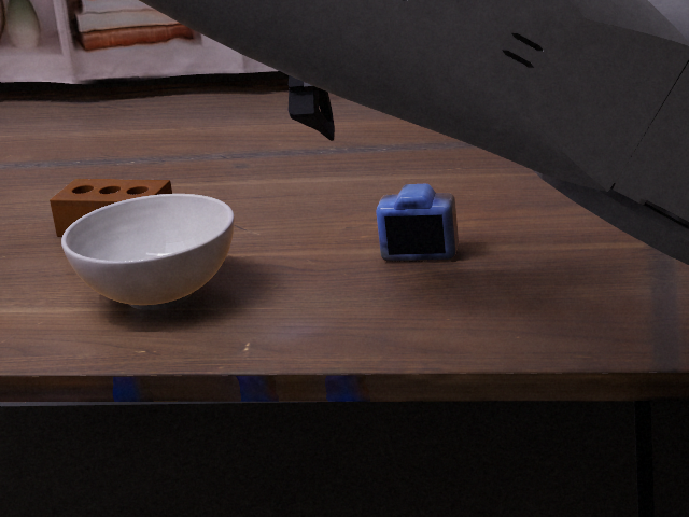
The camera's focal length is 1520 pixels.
(1) Tell me if the point at <202, 334> is nearer to the camera than 0.6 meters.
Options: No | Yes
Solution: No
(2) The point at <444, 40> to the white bowl at pixel <139, 239>, how far?
Options: 0.80 meters | 1.73 meters
Solution: 0.80 meters
(3) what depth is the white bowl at pixel <139, 239> at
Options: 2.02 meters | 0.87 meters | 1.32 meters | 3.08 meters
Solution: 1.32 meters
(4) Who is nearer to the camera, the point at <131, 93> or the point at <451, 486>?
Options: the point at <451, 486> | the point at <131, 93>
Solution: the point at <131, 93>
(5) I want to know how far the point at <33, 172> is from the camera.
Options: 7.03 meters | 14.70 meters | 1.61 meters | 3.36 meters
Solution: 1.61 meters
(6) the depth at the point at <677, 299>?
Options: 3.88 meters | 0.64 meters | 1.17 meters | 2.13 meters
Solution: 1.17 meters
(7) Where along the depth axis is the point at <444, 40>, counting from the camera?
Options: 0.56 meters | 0.13 meters | 0.27 meters
Solution: 0.56 meters
(8) Kindly provide the distance between the point at <131, 93> and the point at <71, 413>.
Options: 0.32 meters | 0.16 meters | 1.24 meters | 0.63 meters
Solution: 1.24 meters
